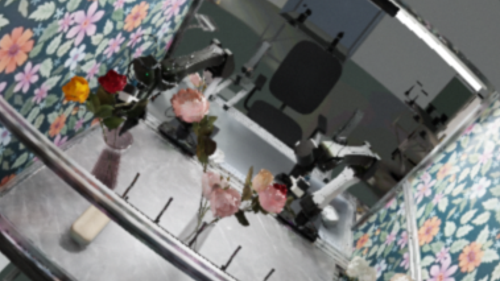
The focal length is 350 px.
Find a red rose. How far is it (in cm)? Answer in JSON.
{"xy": [104, 91], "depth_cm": 72.2}
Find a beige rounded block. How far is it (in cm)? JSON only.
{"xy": [95, 224], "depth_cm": 89.0}
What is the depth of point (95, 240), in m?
0.91
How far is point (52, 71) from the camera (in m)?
0.79
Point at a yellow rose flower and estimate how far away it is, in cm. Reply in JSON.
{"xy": [82, 91], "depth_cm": 65.9}
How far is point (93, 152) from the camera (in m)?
1.11
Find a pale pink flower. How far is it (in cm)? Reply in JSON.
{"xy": [220, 195], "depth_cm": 77.1}
